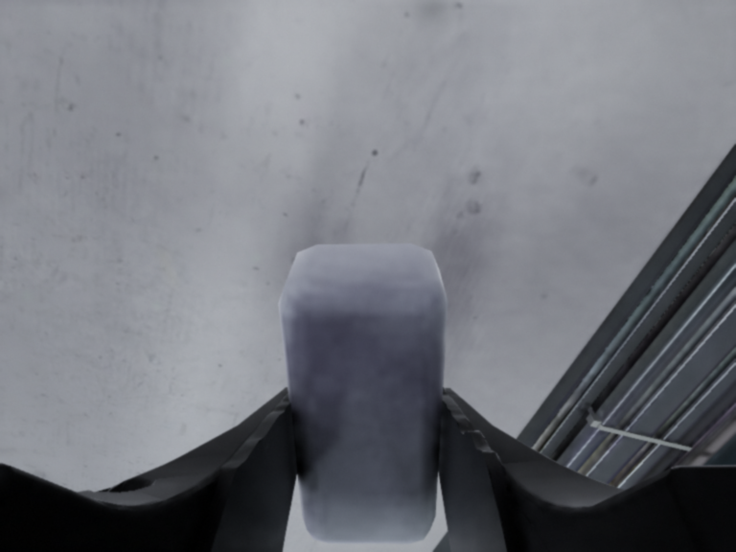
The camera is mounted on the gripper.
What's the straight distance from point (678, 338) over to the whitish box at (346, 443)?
248mm

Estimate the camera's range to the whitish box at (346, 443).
123mm

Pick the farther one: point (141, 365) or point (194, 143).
point (141, 365)

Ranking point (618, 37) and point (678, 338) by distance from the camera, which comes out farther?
point (678, 338)

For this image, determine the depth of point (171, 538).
63mm

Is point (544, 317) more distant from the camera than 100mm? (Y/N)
Y

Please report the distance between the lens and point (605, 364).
314mm

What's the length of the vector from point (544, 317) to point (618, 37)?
141mm

